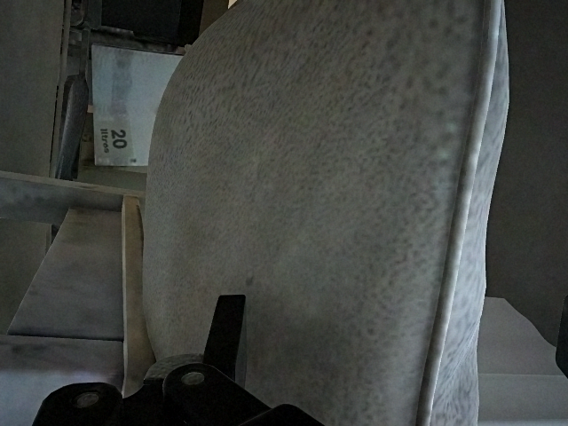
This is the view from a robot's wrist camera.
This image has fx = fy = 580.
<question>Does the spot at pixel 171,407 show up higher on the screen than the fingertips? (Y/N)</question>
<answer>N.</answer>
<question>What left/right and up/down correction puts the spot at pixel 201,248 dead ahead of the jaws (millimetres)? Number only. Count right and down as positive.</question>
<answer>(-59, -7)</answer>
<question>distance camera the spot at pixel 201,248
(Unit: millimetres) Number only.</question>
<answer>194</answer>
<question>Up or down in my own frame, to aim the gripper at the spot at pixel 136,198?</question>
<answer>down</answer>
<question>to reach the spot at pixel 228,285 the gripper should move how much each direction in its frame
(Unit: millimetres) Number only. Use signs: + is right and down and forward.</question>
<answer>(-49, -3, 9)</answer>
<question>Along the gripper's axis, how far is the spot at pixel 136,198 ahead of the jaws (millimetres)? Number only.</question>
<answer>271</answer>
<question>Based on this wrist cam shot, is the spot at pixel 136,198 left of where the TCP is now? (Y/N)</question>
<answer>Y.</answer>
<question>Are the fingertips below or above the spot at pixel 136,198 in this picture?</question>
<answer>Below.</answer>
